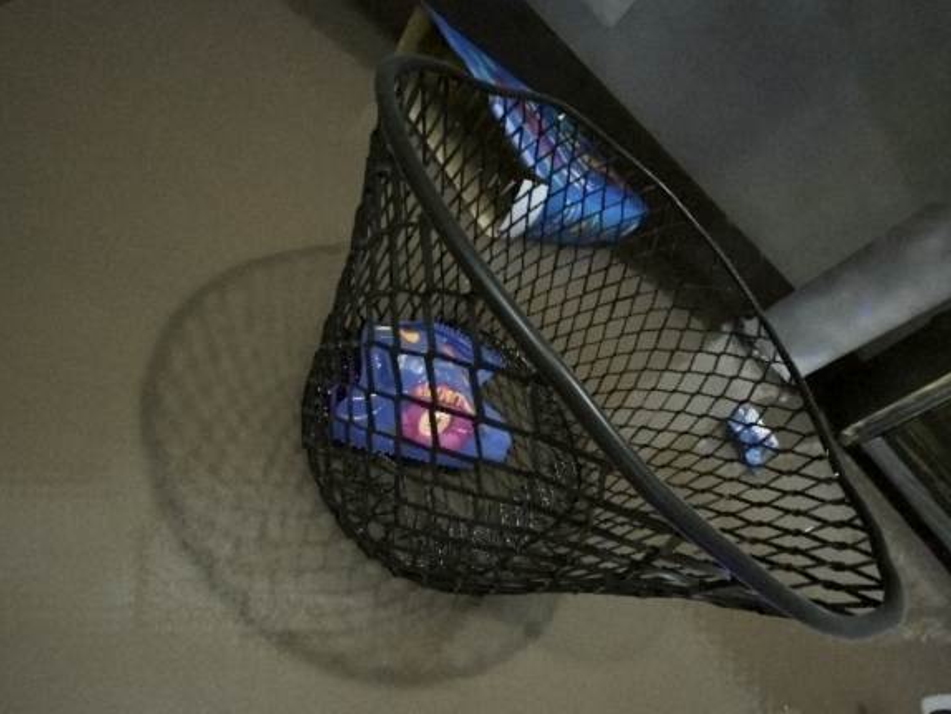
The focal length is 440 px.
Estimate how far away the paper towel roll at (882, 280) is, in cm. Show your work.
Real span ~ 12.8 cm
Edges: (863, 245), (904, 321)
Apparent span = sqrt((904 - 863)**2 + (321 - 245)**2) = 86 px
Distance from the camera = focal length * real span / apparent span = 440 * 12.8 / 86 = 65.5 cm
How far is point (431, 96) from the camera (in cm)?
11.9
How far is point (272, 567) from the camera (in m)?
0.117
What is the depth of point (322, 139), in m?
0.253
